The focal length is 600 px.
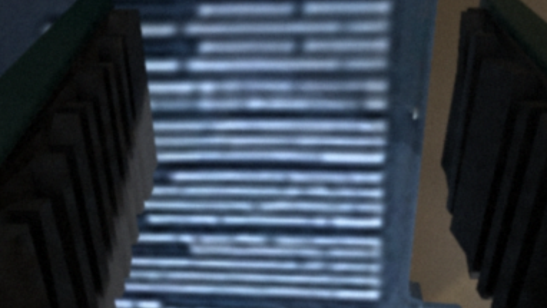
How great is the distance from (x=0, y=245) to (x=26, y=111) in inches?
0.63

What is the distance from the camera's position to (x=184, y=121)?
0.09 meters

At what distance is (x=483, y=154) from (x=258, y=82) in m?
0.03

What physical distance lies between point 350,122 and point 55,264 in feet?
0.16

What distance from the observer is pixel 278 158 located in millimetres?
86

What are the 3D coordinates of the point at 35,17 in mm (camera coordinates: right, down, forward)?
(-33, -19, 82)

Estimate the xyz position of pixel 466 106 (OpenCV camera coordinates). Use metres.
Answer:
(0.021, -0.005, 0.066)

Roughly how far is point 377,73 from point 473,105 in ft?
0.06

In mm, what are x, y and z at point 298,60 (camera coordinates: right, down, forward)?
(3, -13, 80)

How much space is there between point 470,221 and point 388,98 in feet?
0.07

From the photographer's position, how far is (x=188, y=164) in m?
0.09

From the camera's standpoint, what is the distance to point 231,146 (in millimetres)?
86

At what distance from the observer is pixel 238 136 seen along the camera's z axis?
8.5 cm

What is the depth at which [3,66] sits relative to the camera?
85 millimetres

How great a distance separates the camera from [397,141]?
8.3 centimetres

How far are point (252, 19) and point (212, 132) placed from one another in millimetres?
17

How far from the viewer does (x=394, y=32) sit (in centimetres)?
7.8

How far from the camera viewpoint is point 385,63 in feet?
0.26
